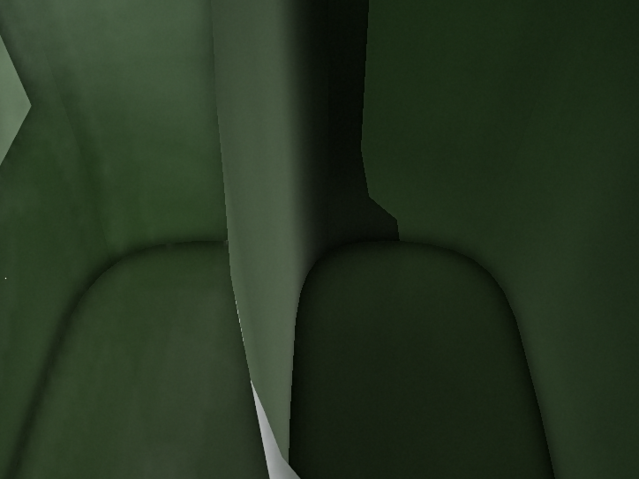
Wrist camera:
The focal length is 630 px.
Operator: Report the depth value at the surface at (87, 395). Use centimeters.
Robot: about 5.6 centimeters
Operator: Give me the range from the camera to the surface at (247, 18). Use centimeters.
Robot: about 2.5 centimeters
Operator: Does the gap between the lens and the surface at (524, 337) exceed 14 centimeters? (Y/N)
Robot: N
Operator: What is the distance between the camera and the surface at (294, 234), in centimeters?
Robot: about 5.4 centimeters
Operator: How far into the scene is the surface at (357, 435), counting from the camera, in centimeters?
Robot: about 5.3 centimeters
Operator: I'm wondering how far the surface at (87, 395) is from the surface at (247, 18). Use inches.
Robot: about 1.7 inches
